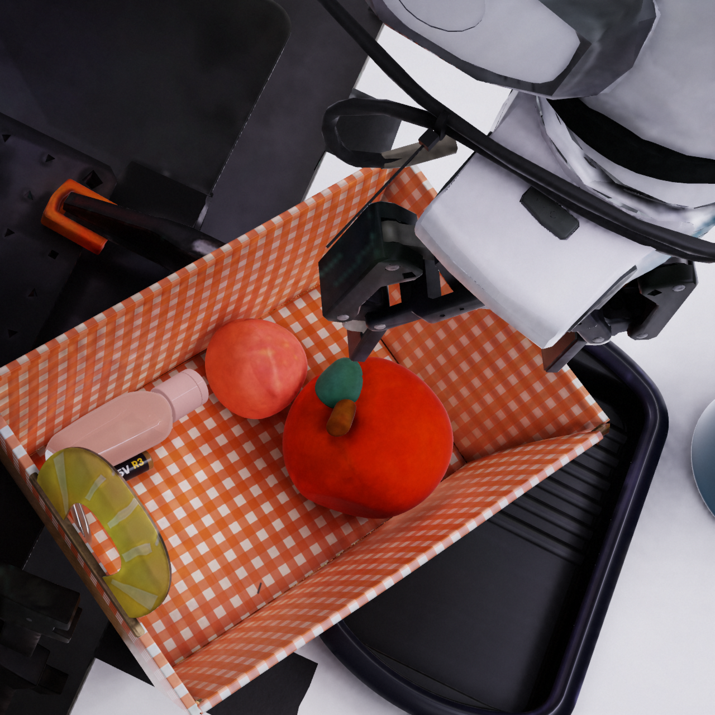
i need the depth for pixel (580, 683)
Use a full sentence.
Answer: In this image, the depth of pixel (580, 683) is roughly 950 mm.
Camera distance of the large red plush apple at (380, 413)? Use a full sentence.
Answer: From where the picture was taken, the large red plush apple at (380, 413) is about 881 mm away.
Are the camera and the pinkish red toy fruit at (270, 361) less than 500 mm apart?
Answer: No.
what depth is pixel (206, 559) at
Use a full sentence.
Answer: In this image, the depth of pixel (206, 559) is roughly 902 mm.
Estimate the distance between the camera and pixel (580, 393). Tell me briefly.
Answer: Pixel (580, 393) appears at a camera distance of 910 mm.
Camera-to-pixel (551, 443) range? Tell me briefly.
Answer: The camera is separated from pixel (551, 443) by 915 mm.
